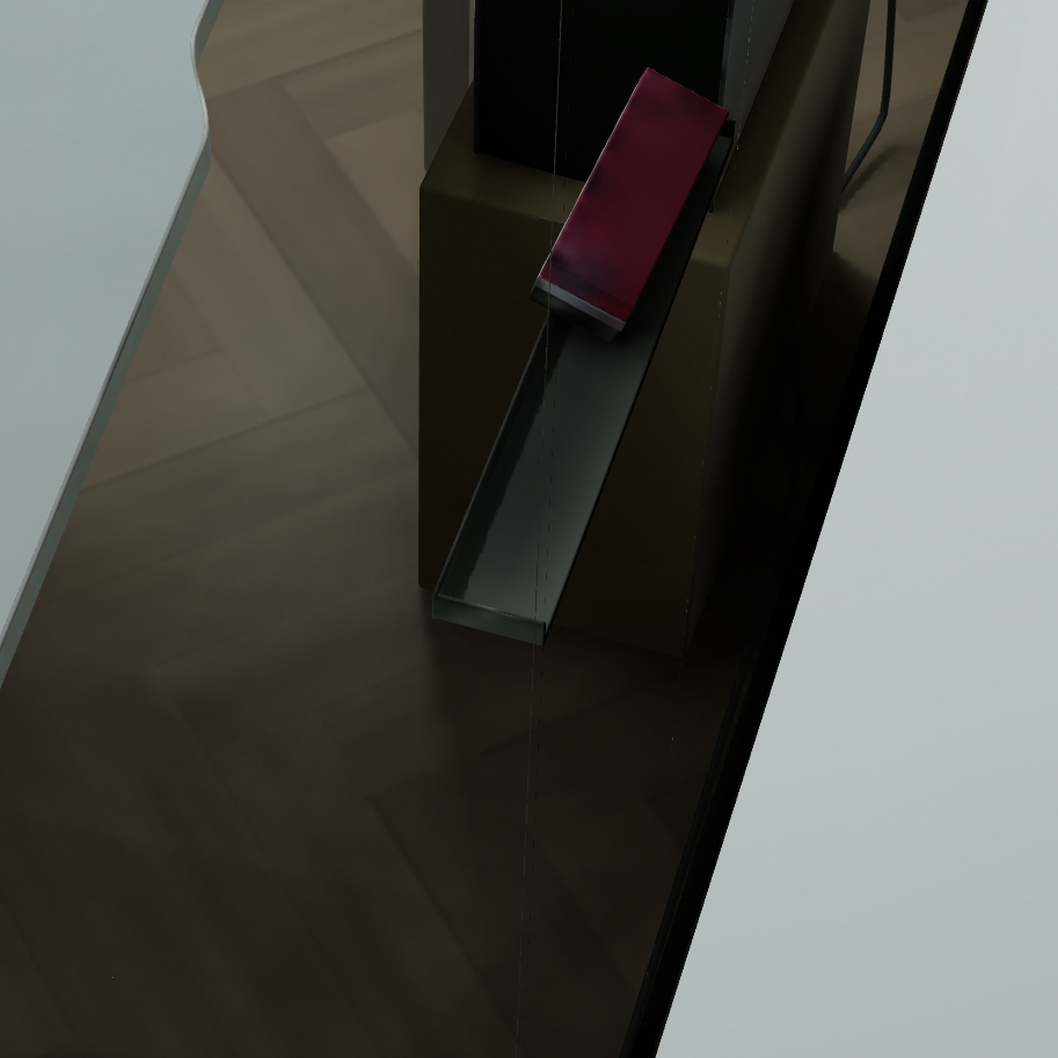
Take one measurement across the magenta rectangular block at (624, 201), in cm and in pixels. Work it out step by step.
Physical size ≈ 4.4 cm
Opposite edges: (586, 182), (674, 228)
Size in the image = √((674 − 586)² + (228 − 182)²) = 99 px
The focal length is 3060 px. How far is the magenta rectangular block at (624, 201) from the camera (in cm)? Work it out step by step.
Depth = focal length × physical size / size in the image = 3060 × 4.4 / 99 = 136.0 cm
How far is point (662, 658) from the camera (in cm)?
234.7
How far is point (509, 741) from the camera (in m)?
2.29
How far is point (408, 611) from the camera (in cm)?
236.4
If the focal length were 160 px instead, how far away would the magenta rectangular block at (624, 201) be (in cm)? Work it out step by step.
Depth = focal length × physical size / size in the image = 160 × 4.4 / 99 = 7.1 cm
